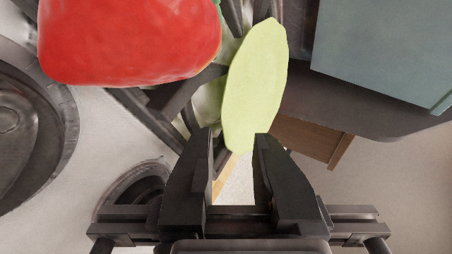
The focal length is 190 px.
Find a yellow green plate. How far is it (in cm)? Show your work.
Pixel: (253, 70)
Opposite edges: (235, 154), (273, 17)
Size in the image = √((273 - 235)² + (154 - 17)²) = 142 px
Physical size ≈ 9.2 cm
Distance = focal length · physical size / size in the image = 190 · 9.2 / 142 = 12.3 cm
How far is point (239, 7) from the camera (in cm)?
9.6
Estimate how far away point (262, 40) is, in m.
0.122
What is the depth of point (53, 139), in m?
0.056
